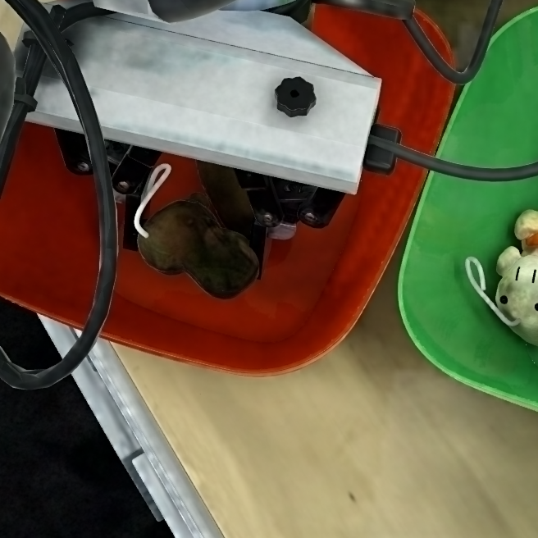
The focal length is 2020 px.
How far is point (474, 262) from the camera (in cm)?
86.5
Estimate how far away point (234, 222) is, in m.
0.93
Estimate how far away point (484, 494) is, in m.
0.88
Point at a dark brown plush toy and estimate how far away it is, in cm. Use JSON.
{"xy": [191, 230], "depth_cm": 87.7}
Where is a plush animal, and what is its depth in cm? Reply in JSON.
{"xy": [528, 295], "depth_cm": 87.0}
